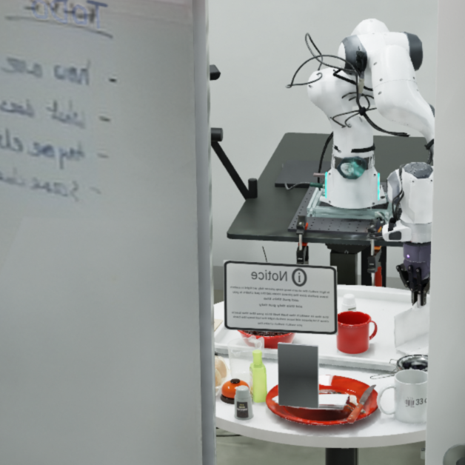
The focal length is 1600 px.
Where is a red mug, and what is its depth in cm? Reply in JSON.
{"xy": [349, 340], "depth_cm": 388.2}
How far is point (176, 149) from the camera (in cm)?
264.9
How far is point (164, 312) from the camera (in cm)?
275.3
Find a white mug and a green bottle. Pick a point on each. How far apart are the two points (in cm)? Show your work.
White mug: at (407, 380), depth ≈ 359.7 cm
Green bottle: at (258, 371), depth ≈ 363.9 cm
Gap in the image plane ≈ 33.6 cm
Depth gap = 363.9 − 359.7 = 4.2 cm
Straight-line distance = √(gap in the image plane² + depth gap²) = √(33.6² + 4.2²) = 33.9 cm
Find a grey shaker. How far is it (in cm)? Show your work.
Location: (245, 397)
Edge pixels: (243, 385), (243, 420)
Apparent size = 420 − 385 = 35 px
Physical size ≈ 7.7 cm
Depth = focal length × physical size / apparent size = 1600 × 7.7 / 35 = 352.0 cm
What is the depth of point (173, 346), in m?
2.770
